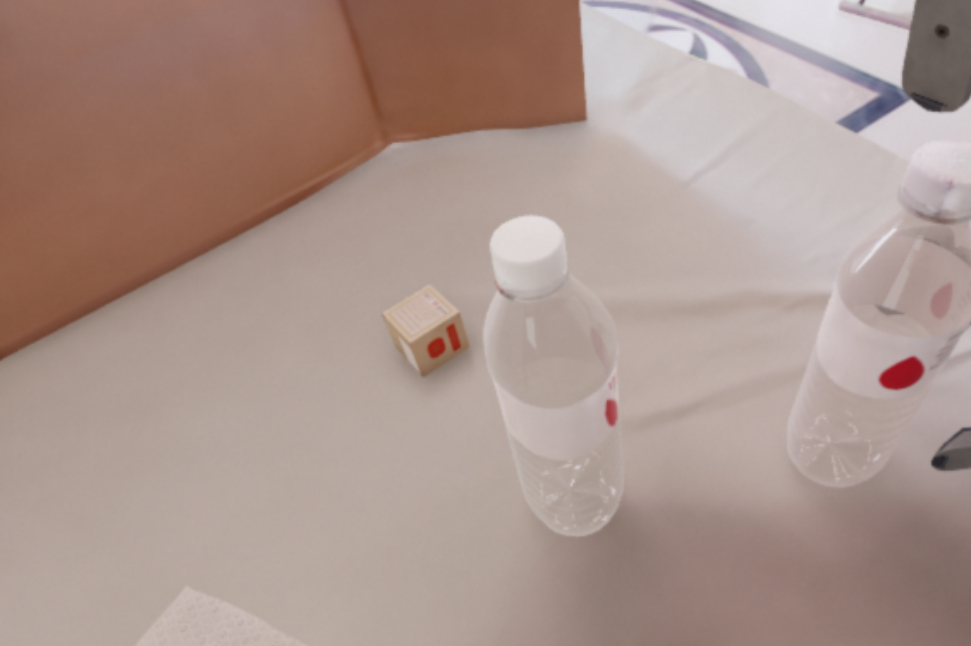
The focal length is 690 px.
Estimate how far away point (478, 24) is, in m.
0.66
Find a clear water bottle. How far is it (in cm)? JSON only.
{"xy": [839, 425], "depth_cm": 37.8}
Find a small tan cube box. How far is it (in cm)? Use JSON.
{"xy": [437, 327], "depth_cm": 51.0}
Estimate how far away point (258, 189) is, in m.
0.66
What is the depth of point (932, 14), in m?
0.20
